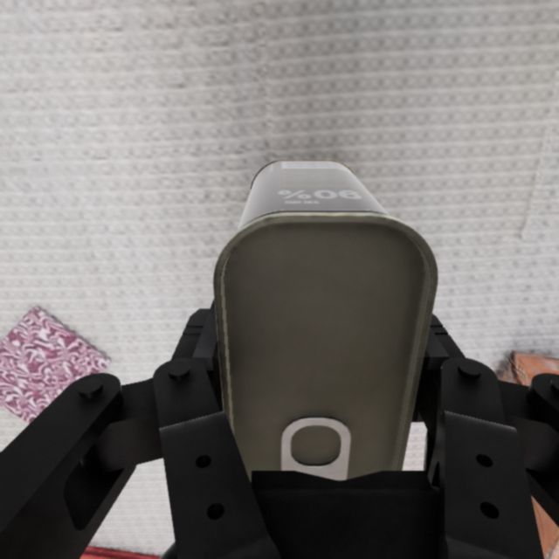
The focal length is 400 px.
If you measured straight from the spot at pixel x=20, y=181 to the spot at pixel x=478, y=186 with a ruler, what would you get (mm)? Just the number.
243

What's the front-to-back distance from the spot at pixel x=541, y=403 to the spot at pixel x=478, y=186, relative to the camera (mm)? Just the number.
126

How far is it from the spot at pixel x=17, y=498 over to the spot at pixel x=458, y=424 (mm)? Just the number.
76

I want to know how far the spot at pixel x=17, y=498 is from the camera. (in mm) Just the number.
64

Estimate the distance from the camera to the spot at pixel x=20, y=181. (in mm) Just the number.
211

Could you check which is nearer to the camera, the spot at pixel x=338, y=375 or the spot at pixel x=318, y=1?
spot at pixel x=338, y=375

